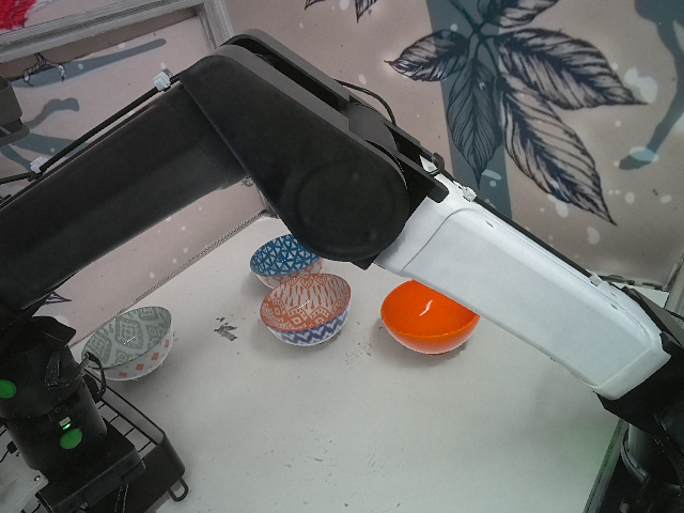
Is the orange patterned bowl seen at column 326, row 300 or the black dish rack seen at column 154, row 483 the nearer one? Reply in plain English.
Of the two, the orange patterned bowl seen at column 326, row 300 and the black dish rack seen at column 154, row 483, the one nearest the camera is the black dish rack.

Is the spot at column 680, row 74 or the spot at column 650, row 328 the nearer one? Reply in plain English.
Of the two, the spot at column 680, row 74 and the spot at column 650, row 328, the one nearest the camera is the spot at column 650, row 328.

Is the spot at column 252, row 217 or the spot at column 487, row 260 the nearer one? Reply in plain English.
Of the two, the spot at column 252, row 217 and the spot at column 487, row 260, the one nearest the camera is the spot at column 487, row 260.

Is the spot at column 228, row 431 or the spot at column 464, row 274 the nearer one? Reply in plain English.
Of the two, the spot at column 228, row 431 and the spot at column 464, row 274, the one nearest the camera is the spot at column 464, row 274.

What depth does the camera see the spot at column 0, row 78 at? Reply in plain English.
From the lens, the spot at column 0, row 78 is about 57.7 cm away.

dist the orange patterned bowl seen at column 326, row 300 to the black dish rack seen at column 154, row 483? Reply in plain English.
The actual distance between the orange patterned bowl seen at column 326, row 300 and the black dish rack seen at column 154, row 483 is close to 30.4 cm.

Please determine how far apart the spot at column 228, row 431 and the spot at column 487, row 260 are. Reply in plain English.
The segment joining the spot at column 228, row 431 and the spot at column 487, row 260 has a length of 39.2 cm.

